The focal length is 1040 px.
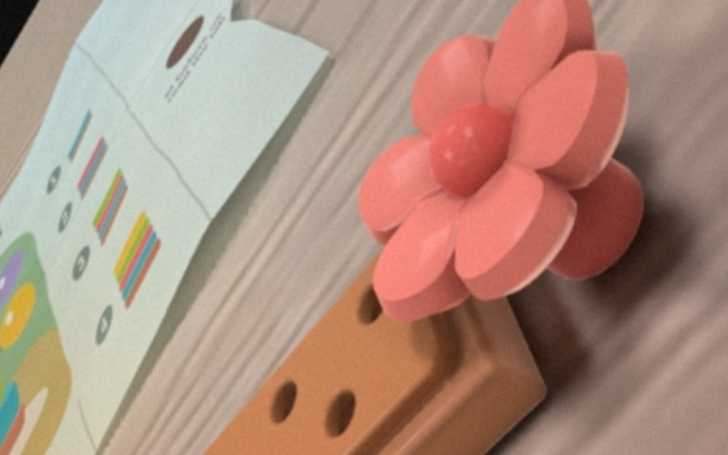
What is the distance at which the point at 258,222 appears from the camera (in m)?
0.207

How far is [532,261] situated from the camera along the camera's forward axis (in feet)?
0.326

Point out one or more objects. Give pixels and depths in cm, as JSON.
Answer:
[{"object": "flat rectangular block", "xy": [355, 382], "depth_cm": 12.9}]

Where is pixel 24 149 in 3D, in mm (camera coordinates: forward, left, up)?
(440, 145, 33)

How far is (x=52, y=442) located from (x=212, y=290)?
0.217 ft

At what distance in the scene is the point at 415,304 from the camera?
0.364 ft

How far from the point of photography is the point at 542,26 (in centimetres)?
11.2

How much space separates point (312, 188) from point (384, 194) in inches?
2.78

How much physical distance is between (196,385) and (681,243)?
11.2cm

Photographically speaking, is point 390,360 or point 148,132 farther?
point 148,132

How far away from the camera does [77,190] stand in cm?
31.0

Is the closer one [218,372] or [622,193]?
[622,193]

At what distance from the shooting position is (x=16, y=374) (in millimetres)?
288

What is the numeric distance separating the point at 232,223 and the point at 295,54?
39mm

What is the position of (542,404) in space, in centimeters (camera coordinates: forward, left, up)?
(12.0, -2.1, -2.1)

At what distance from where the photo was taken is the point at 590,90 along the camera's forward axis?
100 mm

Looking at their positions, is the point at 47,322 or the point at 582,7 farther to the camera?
the point at 47,322

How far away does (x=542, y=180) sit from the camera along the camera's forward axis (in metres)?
0.103
